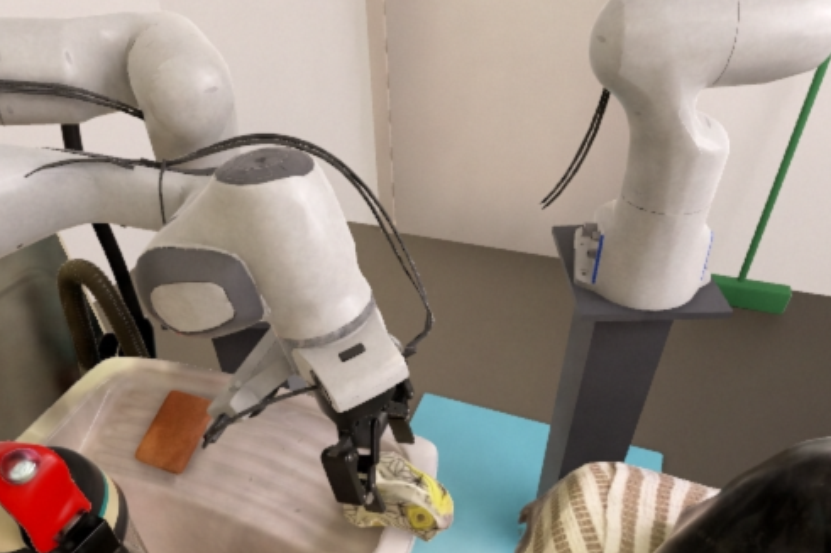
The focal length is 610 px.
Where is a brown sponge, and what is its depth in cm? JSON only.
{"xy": [175, 418], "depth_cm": 79.0}
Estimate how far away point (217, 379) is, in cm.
81.7
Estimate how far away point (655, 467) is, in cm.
152.9
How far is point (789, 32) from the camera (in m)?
0.617
